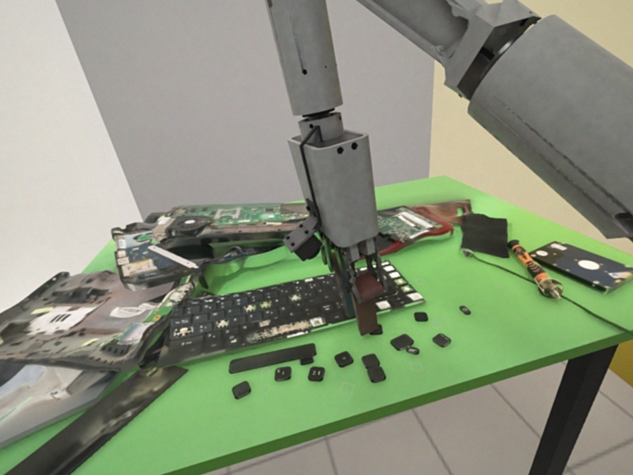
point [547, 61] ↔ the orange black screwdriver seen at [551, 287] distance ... 12.2 inches
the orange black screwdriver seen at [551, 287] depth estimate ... 13.6 inches
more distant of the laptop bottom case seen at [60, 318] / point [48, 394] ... the laptop bottom case seen at [60, 318]
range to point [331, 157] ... 8.3 inches
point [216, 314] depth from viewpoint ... 15.2 inches
